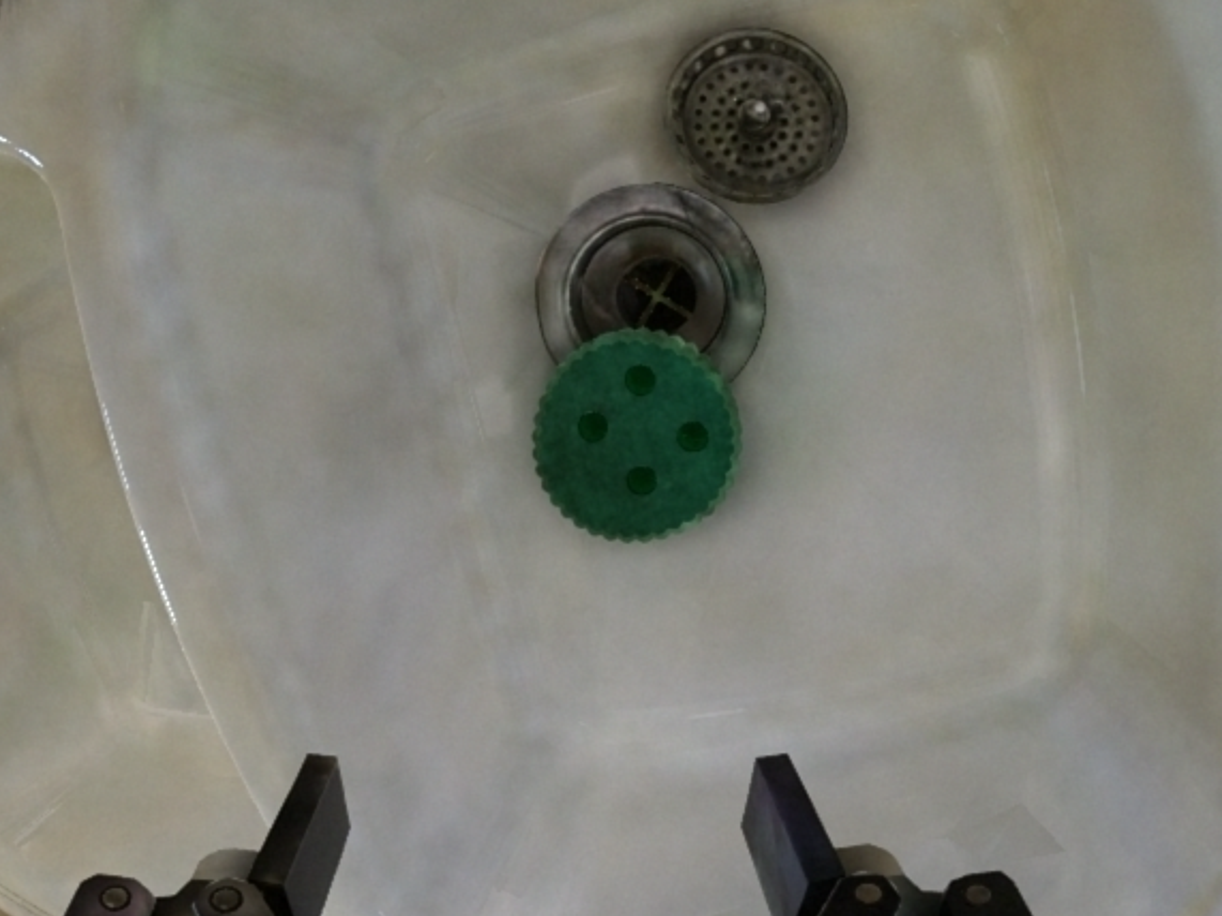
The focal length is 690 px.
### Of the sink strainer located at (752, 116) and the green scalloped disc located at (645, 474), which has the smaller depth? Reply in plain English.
The nearer one is the sink strainer.

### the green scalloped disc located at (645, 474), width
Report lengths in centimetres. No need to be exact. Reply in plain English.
I'd estimate 10 cm.

